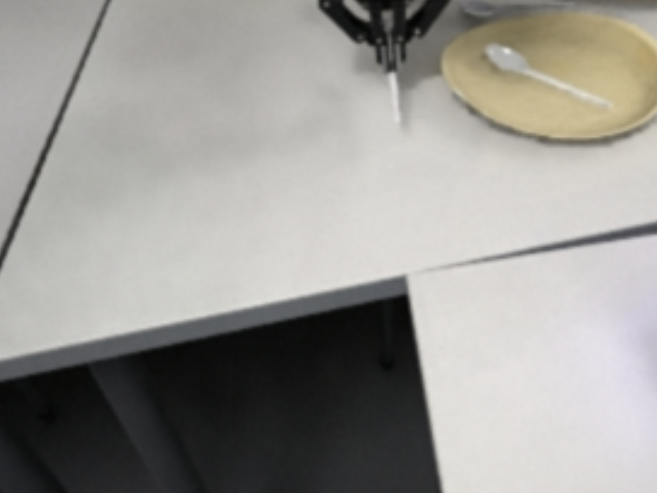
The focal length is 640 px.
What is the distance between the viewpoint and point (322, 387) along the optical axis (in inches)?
52.64

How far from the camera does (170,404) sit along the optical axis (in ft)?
4.504

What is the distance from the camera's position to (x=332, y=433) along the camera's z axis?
1.270m

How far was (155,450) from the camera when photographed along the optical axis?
70.5 centimetres

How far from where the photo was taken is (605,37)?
2.253 feet

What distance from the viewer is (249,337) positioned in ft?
4.754

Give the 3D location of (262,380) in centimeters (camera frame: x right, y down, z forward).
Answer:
(-11.3, 24.7, 137.2)

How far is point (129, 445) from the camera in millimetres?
1330

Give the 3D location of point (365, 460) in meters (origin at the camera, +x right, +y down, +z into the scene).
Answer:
(0.081, 0.362, 1.225)

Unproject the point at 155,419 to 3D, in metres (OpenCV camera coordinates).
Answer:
(-0.151, 0.152, 0.679)

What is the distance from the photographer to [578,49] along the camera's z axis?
0.694m

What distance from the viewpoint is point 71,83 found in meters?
0.784
